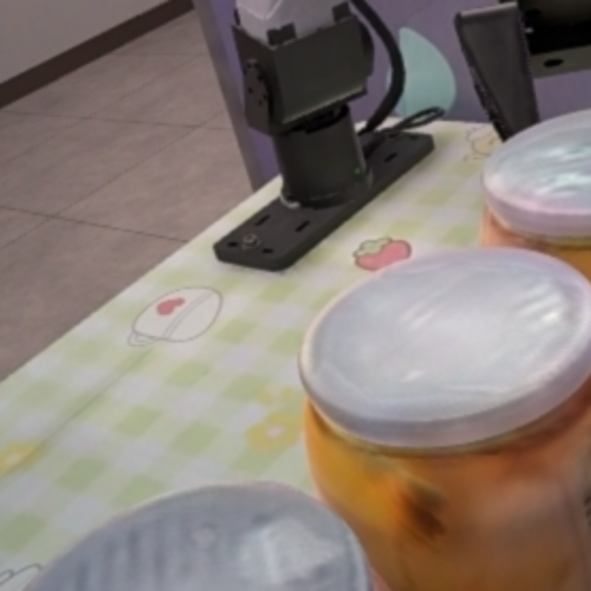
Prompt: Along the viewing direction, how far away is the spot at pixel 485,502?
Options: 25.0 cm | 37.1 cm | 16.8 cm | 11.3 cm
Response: 16.8 cm

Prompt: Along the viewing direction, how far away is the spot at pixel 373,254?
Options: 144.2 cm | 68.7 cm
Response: 68.7 cm

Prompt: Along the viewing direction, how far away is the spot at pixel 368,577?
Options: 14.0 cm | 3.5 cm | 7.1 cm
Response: 14.0 cm

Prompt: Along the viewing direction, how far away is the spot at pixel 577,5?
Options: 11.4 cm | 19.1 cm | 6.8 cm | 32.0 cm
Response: 32.0 cm

